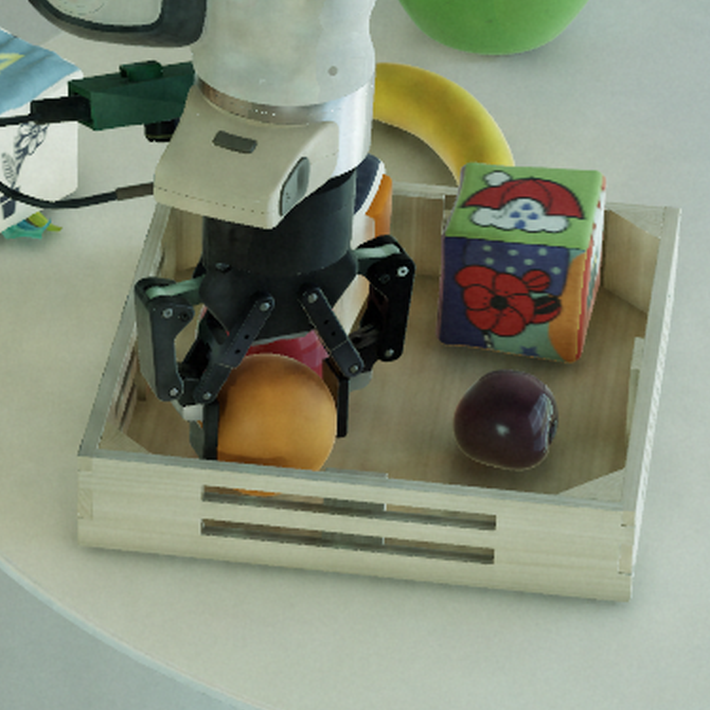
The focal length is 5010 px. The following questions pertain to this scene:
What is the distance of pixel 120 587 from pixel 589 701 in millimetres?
247

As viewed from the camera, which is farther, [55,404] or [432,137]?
[432,137]

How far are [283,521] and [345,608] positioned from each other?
55 mm

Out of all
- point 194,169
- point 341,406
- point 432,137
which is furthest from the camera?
point 432,137

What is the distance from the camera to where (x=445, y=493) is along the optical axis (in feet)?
8.18

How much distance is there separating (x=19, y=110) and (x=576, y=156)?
0.34 metres

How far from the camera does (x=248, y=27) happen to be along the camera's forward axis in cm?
237.7

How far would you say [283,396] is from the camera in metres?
2.52

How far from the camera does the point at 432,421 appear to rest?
2639 mm

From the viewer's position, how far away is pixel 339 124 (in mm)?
2413

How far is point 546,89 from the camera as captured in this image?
2.95 metres

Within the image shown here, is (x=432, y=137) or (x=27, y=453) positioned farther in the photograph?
(x=432, y=137)

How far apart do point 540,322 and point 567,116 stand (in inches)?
11.10

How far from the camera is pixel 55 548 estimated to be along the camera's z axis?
8.329 ft

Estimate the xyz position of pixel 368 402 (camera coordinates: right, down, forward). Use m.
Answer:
(0.007, 0.025, 2.652)

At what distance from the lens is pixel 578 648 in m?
2.48

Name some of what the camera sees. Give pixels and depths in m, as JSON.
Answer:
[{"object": "green bowl", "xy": [510, 16], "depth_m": 2.938}, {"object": "colorful block", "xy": [497, 220], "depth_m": 2.655}, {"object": "dark red plum", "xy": [506, 434], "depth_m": 2.572}]

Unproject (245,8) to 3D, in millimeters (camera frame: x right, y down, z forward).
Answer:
(-52, -164, 2372)
